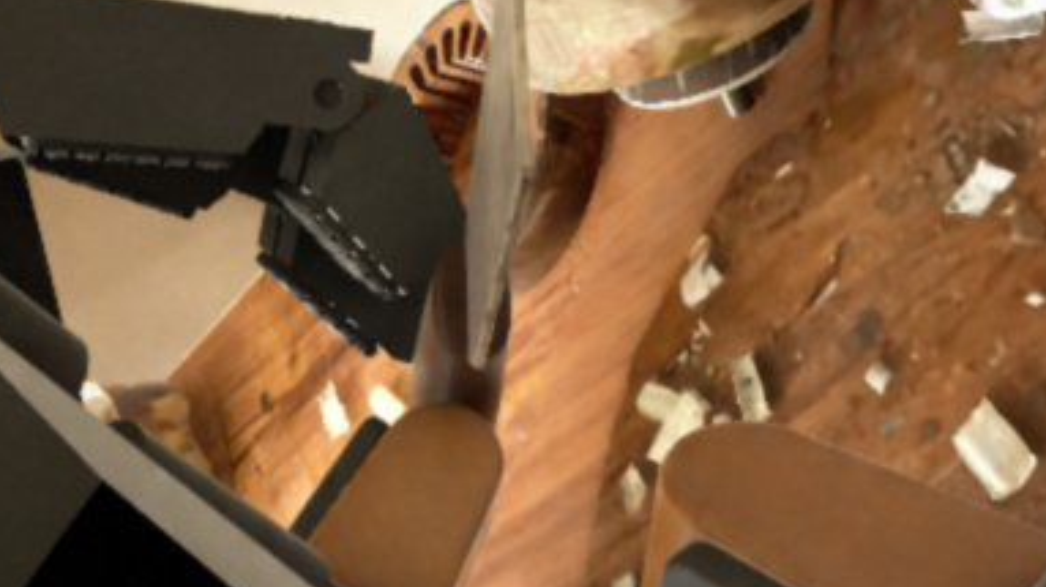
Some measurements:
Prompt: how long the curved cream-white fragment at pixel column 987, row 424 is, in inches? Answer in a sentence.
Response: The true length of the curved cream-white fragment at pixel column 987, row 424, not its pixel size, is 0.7 inches.

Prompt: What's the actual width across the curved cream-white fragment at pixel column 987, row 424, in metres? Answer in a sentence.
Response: A gripper closing on the curved cream-white fragment at pixel column 987, row 424 needs an opening of about 0.012 metres.

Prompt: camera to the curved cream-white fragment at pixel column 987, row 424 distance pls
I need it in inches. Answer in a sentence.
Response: The distance from the camera to the curved cream-white fragment at pixel column 987, row 424 is 12.1 inches.

